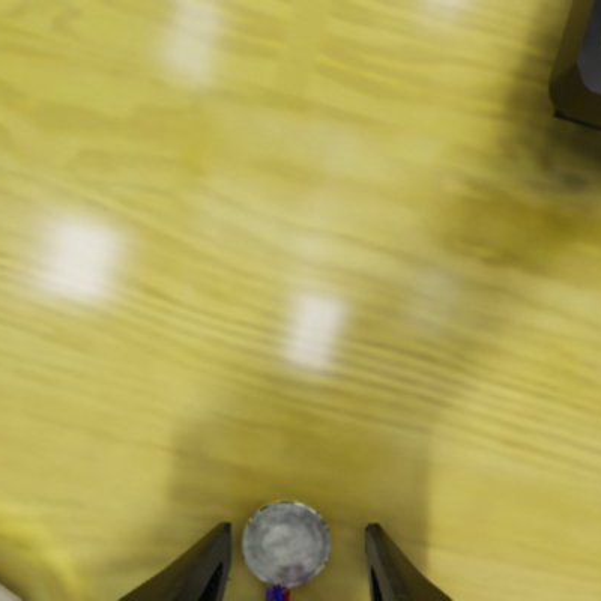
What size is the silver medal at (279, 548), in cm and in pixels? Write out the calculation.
Actual span ≈ 3.6 cm
Edges: (255, 573), (316, 512)
Span in pixels = √((316 - 255)² + (573 - 512)²) = 86 px
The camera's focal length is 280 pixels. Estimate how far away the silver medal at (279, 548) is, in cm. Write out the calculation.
Distance from the camera = focal length · actual span / span in pixels = 280 · 3.6 / 86 = 11.7 cm
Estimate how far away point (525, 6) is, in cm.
11.2
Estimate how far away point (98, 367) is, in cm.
11.5
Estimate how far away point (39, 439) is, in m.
0.12
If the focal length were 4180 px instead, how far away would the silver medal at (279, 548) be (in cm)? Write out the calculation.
Distance from the camera = focal length · actual span / span in pixels = 4180 · 3.6 / 86 = 175.0 cm
